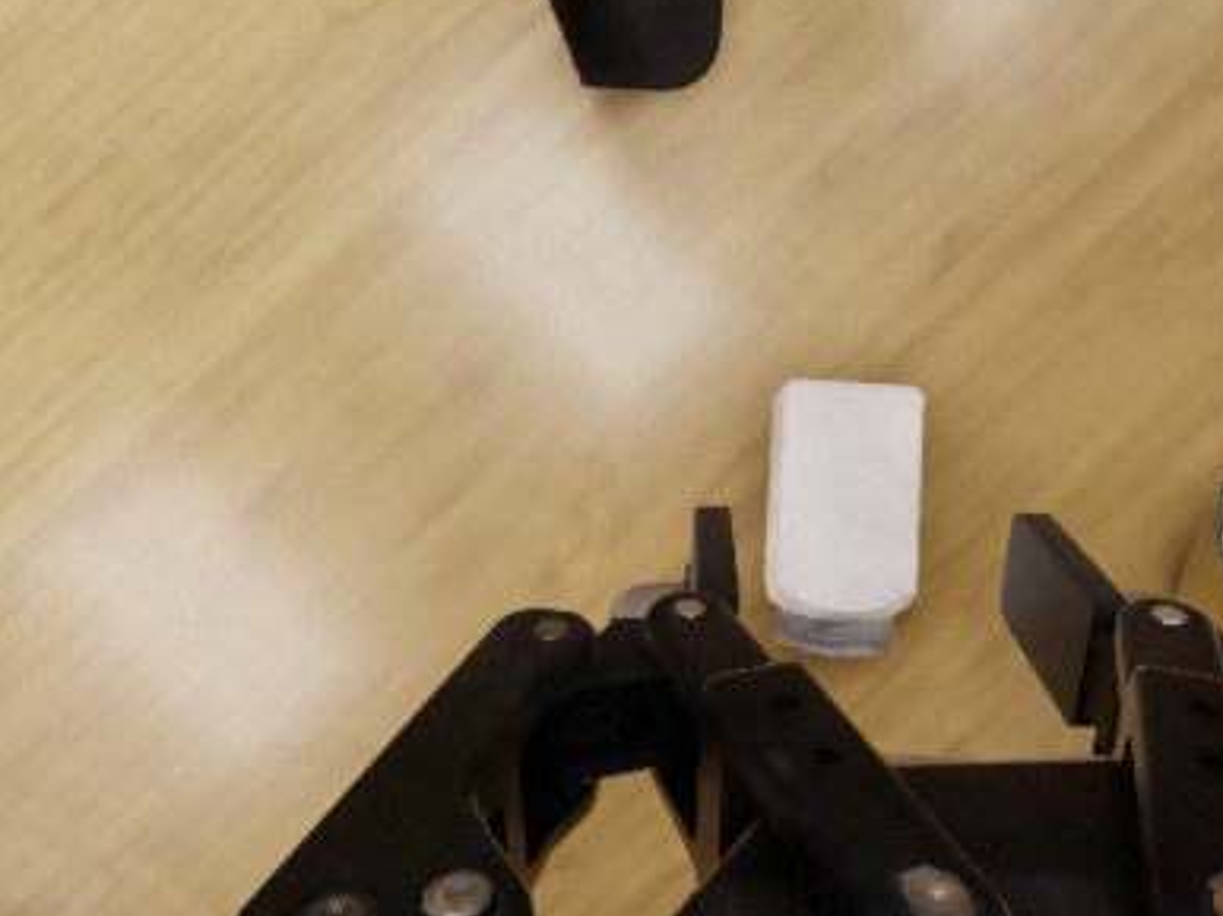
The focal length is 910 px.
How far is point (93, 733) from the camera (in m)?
0.252
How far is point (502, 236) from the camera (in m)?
0.255
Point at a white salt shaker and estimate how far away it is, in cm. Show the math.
Pixel: (866, 559)
Edges: (838, 620), (850, 384)
Apparent span = sqrt((850 - 838)^2 + (620 - 384)^2) = 236 px
Physical span: about 5.7 cm
Distance = focal length * physical span / apparent span = 910 * 5.7 / 236 = 22.0 cm
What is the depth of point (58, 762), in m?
0.252
